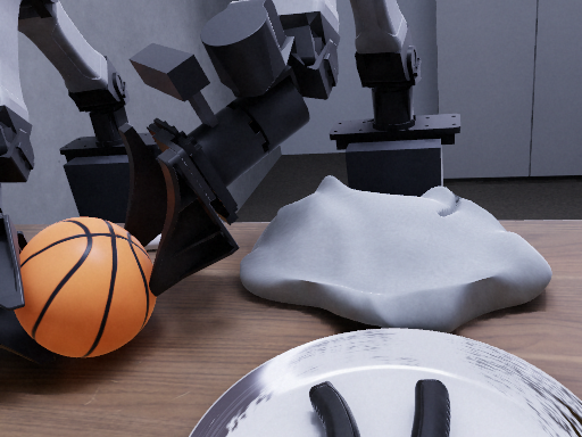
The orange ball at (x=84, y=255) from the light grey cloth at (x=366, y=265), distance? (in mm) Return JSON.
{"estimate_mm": 226}
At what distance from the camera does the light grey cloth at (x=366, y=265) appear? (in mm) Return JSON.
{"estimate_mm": 481}
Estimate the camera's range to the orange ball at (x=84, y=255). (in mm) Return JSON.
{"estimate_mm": 437}
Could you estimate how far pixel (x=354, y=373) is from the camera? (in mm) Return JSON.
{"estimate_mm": 419}
